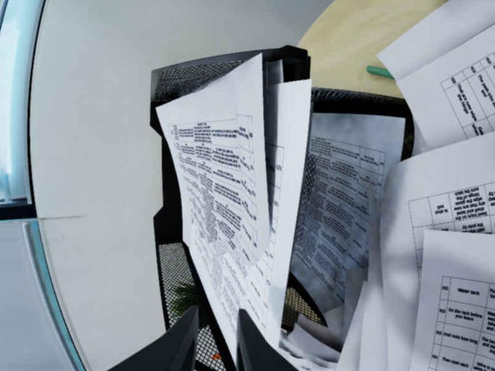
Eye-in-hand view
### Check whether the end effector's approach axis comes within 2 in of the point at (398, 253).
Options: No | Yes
No

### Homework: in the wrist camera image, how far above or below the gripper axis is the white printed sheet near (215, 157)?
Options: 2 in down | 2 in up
2 in up

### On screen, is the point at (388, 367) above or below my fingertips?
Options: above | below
below

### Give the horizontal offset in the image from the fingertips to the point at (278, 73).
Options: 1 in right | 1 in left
1 in right

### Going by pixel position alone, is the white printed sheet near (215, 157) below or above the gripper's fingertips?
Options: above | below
above

